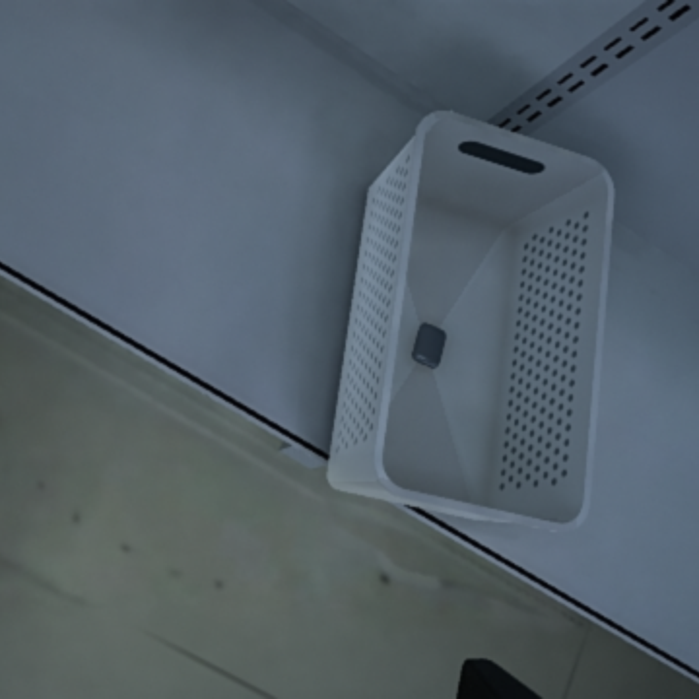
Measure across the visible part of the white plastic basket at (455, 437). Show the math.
Actual span ≈ 16.6 cm
Edge pixels: (351, 299), (603, 336)
Apparent span = √((603 − 351)² + (336 − 299)²) = 255 px
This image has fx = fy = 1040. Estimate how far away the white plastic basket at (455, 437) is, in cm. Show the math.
Distance from the camera = focal length × actual span ÷ apparent span = 1040 × 16.6 ÷ 255 = 67.7 cm
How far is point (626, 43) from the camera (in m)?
0.66
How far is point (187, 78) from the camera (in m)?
0.73
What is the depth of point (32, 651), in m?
0.73
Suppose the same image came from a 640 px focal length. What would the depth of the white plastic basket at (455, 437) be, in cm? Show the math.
Distance from the camera = focal length × actual span ÷ apparent span = 640 × 16.6 ÷ 255 = 41.7 cm
